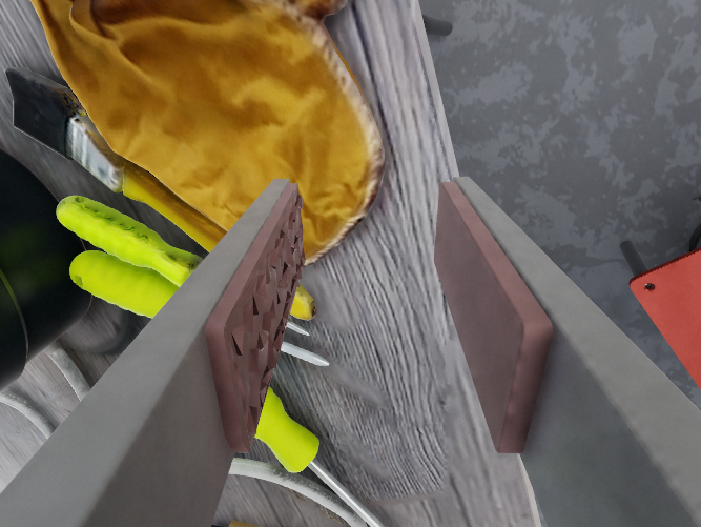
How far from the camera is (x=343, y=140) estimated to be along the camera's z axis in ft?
0.508

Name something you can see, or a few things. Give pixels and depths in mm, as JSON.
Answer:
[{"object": "green screwdriver", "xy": [301, 441], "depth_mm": 231}, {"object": "white power cord", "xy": [300, 481], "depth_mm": 251}]

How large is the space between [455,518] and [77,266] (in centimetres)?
25.2

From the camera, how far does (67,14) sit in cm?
16.6

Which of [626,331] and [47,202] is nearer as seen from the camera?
[47,202]

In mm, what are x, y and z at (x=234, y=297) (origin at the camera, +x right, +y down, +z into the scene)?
(-13, 4, 48)

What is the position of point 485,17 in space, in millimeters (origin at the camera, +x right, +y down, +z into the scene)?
(226, -413, 706)

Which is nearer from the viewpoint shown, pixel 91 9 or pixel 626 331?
pixel 91 9

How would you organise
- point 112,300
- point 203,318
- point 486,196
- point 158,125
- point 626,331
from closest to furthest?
1. point 203,318
2. point 486,196
3. point 158,125
4. point 112,300
5. point 626,331

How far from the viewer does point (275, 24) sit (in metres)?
0.145

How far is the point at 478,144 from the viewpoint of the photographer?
792mm

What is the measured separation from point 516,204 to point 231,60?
756 millimetres

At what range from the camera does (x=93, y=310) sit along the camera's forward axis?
0.883 ft

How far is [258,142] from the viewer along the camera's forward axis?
16.6 centimetres

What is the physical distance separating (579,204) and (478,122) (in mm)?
244

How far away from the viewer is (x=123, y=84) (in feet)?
0.576

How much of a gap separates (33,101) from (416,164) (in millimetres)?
177

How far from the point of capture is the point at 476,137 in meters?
0.788
